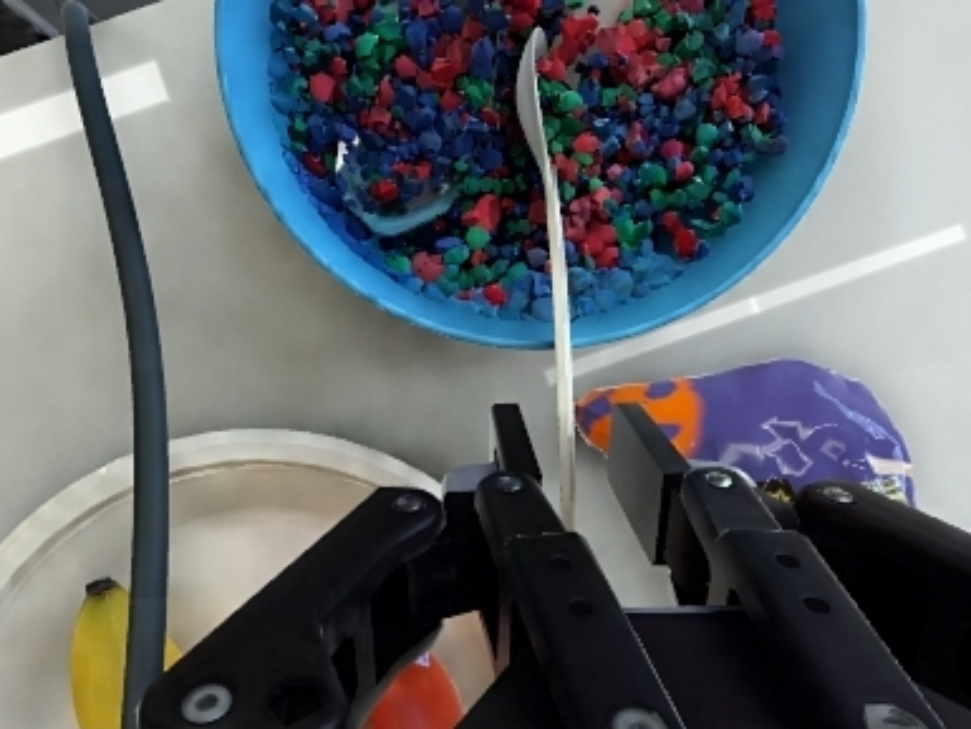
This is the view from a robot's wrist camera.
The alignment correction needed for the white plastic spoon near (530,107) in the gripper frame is 0.005 m left and 0.079 m up.
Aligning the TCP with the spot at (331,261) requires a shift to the left.
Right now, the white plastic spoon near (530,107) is 0.091 m from the gripper tips.
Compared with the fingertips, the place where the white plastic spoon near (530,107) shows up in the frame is higher.
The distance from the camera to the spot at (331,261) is 0.188 m.
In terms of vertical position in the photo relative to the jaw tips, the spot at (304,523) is further down.
